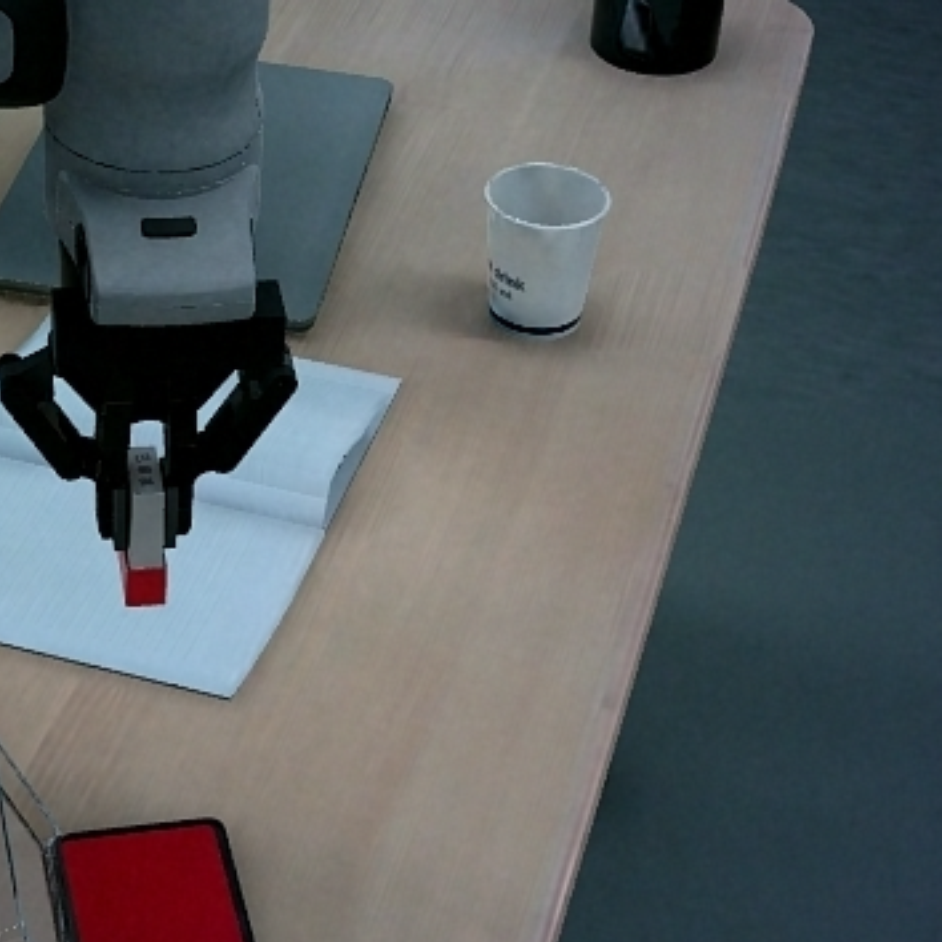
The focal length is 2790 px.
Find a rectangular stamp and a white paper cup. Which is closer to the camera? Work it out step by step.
Rectangular stamp: at (137, 565), depth ~ 124.2 cm
White paper cup: at (541, 224), depth ~ 167.3 cm
Depths: 124.2 < 167.3
Closer: rectangular stamp
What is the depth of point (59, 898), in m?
1.277
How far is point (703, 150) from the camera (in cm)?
184.0
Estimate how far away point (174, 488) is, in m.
1.225
